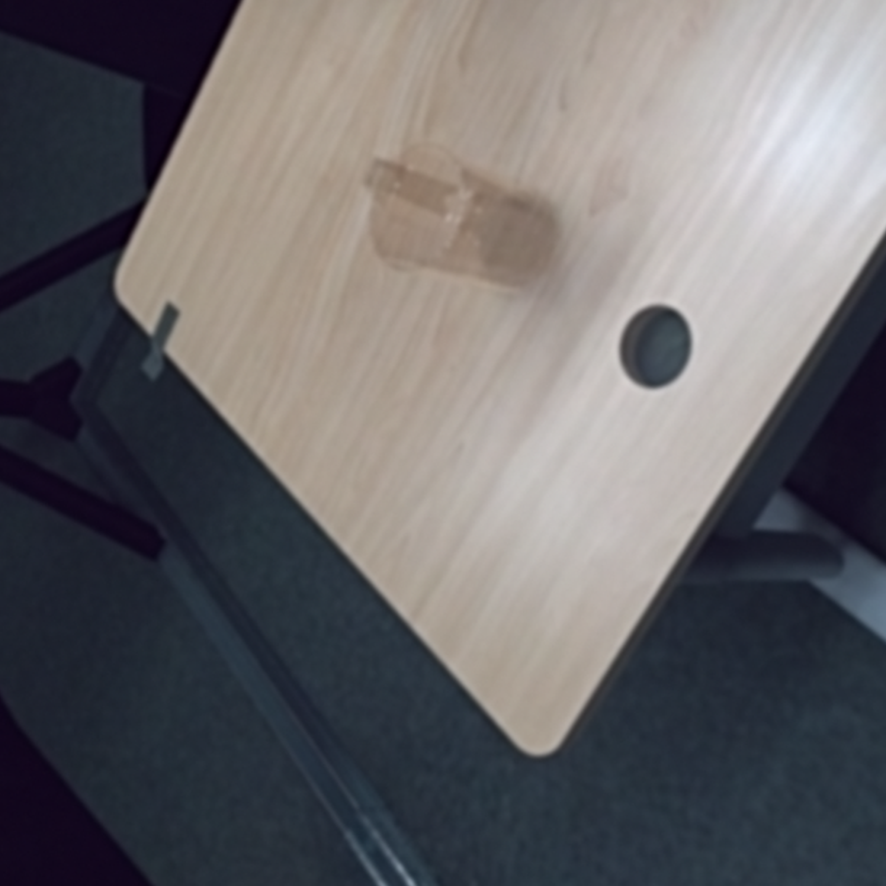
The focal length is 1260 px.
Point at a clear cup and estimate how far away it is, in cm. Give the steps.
Position in the image: (445, 240)
Edges: (372, 195), (560, 245)
Span in the image = sqrt((560 - 372)**2 + (245 - 195)**2) = 195 px
Real span ~ 12.1 cm
Depth = focal length * real span / span in the image = 1260 * 12.1 / 195 = 78.2 cm
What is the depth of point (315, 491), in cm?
90.3
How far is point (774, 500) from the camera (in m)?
1.327
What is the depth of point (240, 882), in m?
1.842
